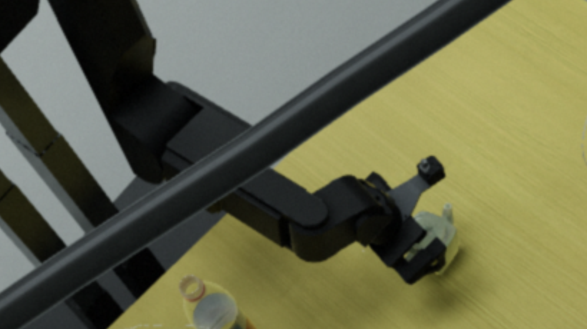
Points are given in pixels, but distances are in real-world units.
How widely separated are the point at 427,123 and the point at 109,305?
57.9 centimetres

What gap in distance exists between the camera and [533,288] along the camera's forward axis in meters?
2.088

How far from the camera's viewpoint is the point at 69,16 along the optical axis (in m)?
1.857

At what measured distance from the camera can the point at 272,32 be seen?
332.8cm

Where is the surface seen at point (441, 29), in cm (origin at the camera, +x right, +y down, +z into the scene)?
(7.4, -6.8, 80.1)

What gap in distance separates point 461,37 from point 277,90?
38.70 inches

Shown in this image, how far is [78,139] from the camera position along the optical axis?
10.896ft

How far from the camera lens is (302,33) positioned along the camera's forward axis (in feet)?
10.845

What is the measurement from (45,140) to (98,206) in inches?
7.70

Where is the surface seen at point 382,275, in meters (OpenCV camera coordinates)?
(0.120, 0.150, 2.152)

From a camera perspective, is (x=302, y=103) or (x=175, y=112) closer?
(x=302, y=103)

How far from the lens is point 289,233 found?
6.377 ft

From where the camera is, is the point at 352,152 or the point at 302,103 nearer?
the point at 302,103

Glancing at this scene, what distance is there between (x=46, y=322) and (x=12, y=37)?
1132mm

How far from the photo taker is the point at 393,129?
226.1 cm

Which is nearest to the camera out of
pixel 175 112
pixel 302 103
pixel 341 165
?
pixel 302 103

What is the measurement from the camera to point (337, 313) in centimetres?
214.0
